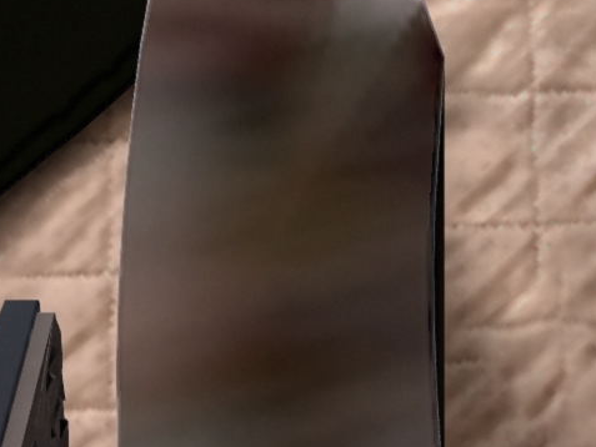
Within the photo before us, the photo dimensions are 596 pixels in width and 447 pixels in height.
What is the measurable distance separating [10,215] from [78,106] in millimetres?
30

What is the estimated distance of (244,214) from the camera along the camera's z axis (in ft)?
0.620

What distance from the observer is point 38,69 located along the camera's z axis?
302mm

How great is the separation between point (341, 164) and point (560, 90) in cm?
13.2

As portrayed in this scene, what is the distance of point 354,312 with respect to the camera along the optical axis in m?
0.186

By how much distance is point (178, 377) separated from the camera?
0.186 metres

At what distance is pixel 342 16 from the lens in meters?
0.193

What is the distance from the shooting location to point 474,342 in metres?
0.302

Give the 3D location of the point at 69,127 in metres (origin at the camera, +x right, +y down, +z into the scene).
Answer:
(-0.052, -0.022, 0.300)

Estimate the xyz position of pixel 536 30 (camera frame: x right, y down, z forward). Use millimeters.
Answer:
(55, -45, 310)

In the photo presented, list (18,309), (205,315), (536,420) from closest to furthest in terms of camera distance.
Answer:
1. (18,309)
2. (205,315)
3. (536,420)

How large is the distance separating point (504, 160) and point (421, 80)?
0.393ft

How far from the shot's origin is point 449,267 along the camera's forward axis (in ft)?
1.000

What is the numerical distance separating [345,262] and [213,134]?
2.7cm

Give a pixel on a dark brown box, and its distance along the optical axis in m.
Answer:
(339,232), 0.188 m

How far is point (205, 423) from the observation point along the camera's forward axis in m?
0.185

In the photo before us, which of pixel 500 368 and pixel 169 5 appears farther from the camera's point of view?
pixel 500 368

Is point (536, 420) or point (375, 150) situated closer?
point (375, 150)
